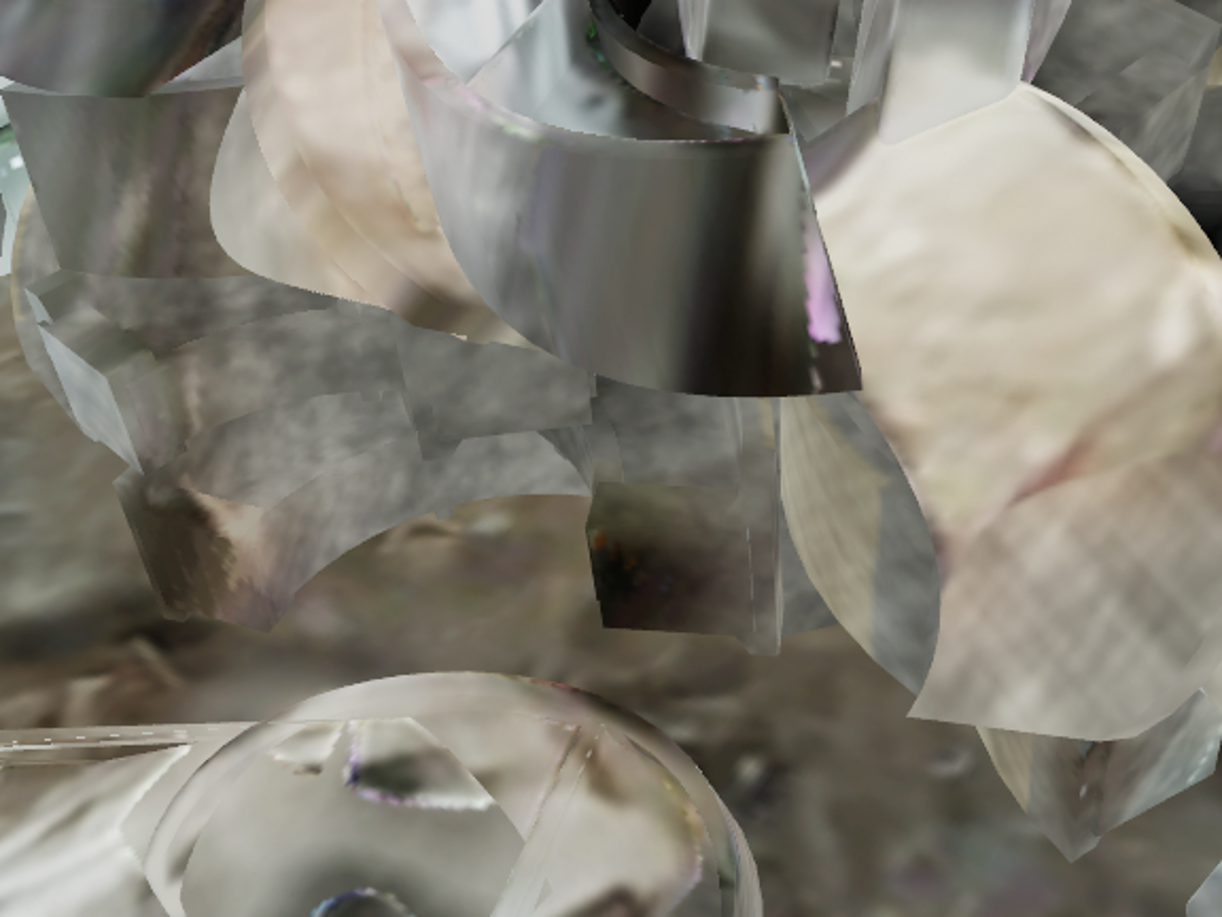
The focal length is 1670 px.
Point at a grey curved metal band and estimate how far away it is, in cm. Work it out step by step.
Pixel: (539, 185)
Edge pixels: (435, 208), (786, 107)
Size in pixels = sqrt((786 - 435)^2 + (208 - 107)^2) = 365 px
Actual size: about 4.2 cm
Depth = focal length * actual size / size in pixels = 1670 * 4.2 / 365 = 19.2 cm
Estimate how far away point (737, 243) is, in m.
0.174
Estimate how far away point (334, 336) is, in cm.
26.1
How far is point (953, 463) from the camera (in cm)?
17.3
